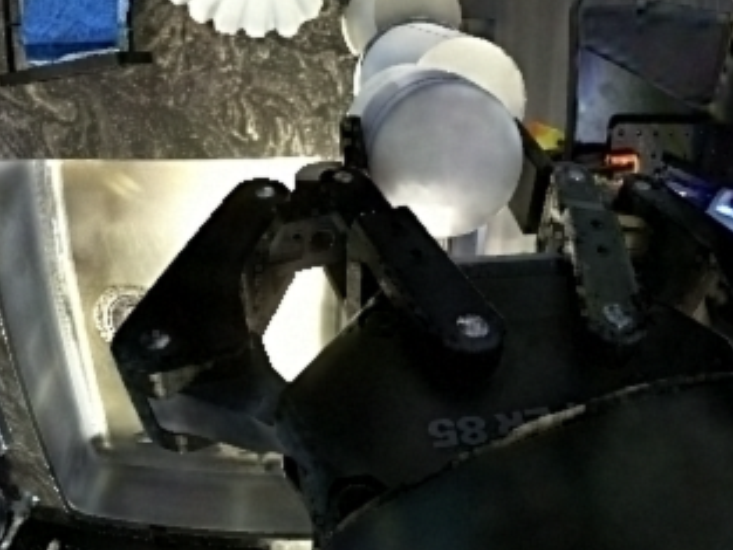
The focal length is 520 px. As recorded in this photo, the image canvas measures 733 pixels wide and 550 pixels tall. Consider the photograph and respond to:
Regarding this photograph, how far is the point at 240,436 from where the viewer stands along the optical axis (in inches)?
3.30

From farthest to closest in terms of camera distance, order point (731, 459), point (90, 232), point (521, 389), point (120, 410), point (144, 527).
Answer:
1. point (120, 410)
2. point (144, 527)
3. point (90, 232)
4. point (521, 389)
5. point (731, 459)

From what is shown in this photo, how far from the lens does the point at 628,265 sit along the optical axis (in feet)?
0.299

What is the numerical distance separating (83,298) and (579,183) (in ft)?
2.241

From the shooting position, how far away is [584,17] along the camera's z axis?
1.554 feet

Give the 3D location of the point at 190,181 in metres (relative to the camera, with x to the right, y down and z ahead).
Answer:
(-0.209, -0.107, 0.591)

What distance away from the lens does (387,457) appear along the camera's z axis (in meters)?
0.069

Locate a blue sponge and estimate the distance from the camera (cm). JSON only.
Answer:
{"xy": [78, 24], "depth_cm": 31.6}

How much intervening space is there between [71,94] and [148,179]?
190mm

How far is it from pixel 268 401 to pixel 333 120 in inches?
15.25

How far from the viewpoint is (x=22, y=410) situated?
1.778 feet

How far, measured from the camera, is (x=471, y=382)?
7.9cm

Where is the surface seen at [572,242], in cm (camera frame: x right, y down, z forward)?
(4.0, -0.5, 9.8)

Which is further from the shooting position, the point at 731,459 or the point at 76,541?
the point at 76,541

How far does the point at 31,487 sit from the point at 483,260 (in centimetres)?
76.6

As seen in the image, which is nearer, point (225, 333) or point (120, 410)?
point (225, 333)

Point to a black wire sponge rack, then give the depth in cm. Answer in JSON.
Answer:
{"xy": [139, 57], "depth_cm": 35.5}

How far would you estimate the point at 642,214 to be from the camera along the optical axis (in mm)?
119

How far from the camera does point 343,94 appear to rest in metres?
0.428
